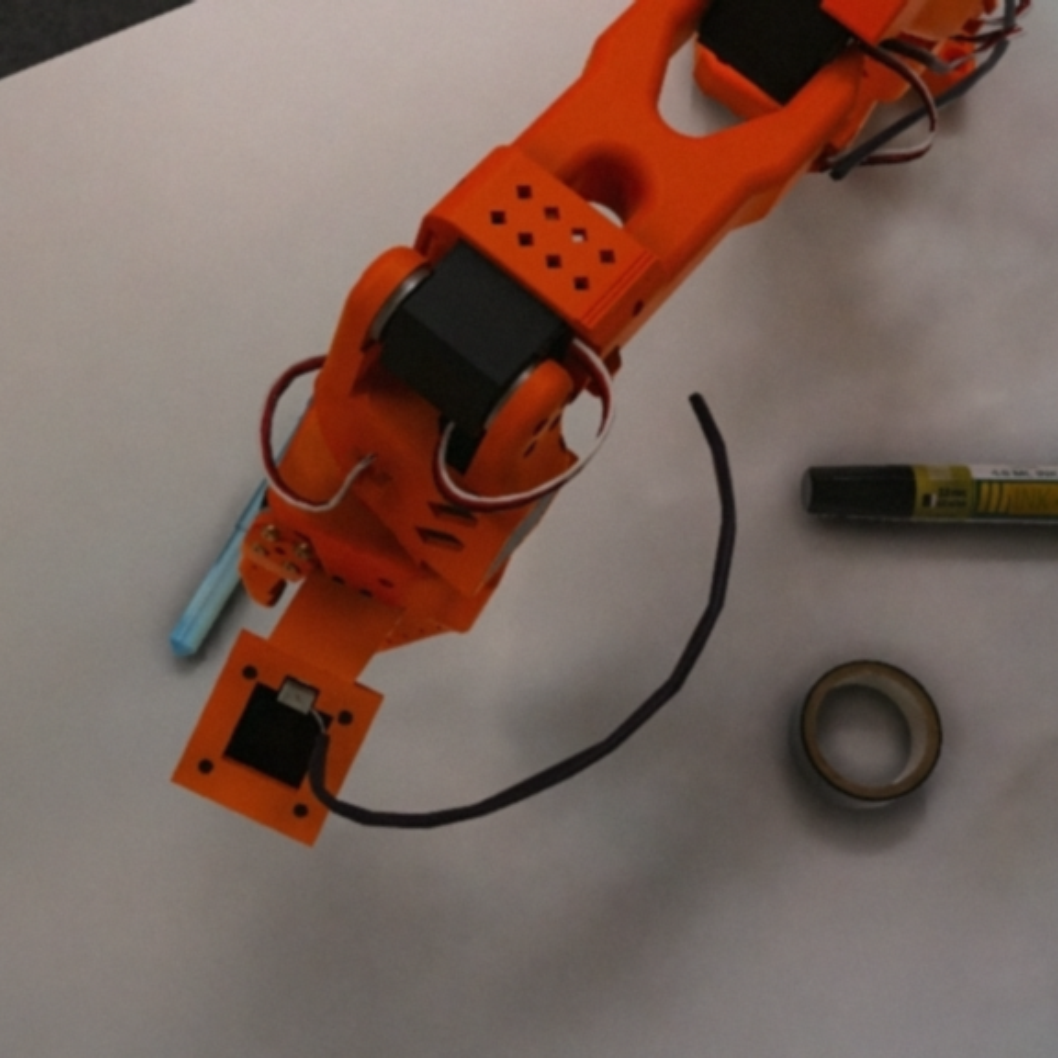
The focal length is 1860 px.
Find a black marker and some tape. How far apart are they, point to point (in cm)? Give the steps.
Black marker: pixel (1042, 498), depth ≈ 63.2 cm
Tape: pixel (810, 761), depth ≈ 60.7 cm
Gap across the image ≈ 12.1 cm
Depth gap = 63.2 - 60.7 = 2.5 cm
Distance = √(gap across the image² + depth gap²) = √(12.1² + 2.5²) = 12.4 cm
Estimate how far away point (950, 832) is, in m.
0.620
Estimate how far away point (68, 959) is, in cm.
60.2
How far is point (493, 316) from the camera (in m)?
0.418
